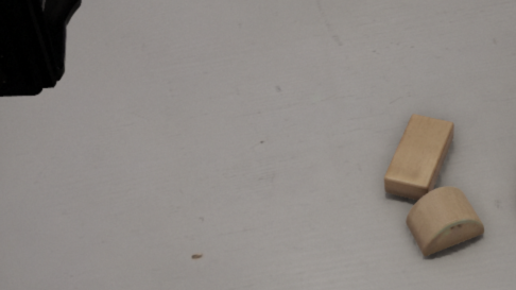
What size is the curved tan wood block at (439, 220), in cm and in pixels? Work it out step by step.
Physical size ≈ 4.2 cm
Edges: (412, 234), (471, 205)
Size in pixels = √((471 − 412)² + (234 − 205)²) = 66 px
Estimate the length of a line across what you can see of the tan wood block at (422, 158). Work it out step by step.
Physical size ≈ 3.2 cm
Edges: (397, 148), (441, 166)
Size in pixels = √((441 − 397)² + (166 − 148)²) = 48 px
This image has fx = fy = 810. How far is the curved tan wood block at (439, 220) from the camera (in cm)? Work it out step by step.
Distance = focal length × physical size ÷ size in pixels = 810 × 4.2 ÷ 66 = 51.5 cm
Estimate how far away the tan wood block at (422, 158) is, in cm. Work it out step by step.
Distance = focal length × physical size ÷ size in pixels = 810 × 3.2 ÷ 48 = 54.0 cm
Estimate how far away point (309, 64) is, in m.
0.627
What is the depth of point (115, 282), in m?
0.530
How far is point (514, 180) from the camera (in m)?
0.544
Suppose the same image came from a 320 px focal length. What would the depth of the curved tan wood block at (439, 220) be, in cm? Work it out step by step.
Distance = focal length × physical size ÷ size in pixels = 320 × 4.2 ÷ 66 = 20.4 cm
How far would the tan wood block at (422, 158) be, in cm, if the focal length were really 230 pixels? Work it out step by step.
Distance = focal length × physical size ÷ size in pixels = 230 × 3.2 ÷ 48 = 15.3 cm
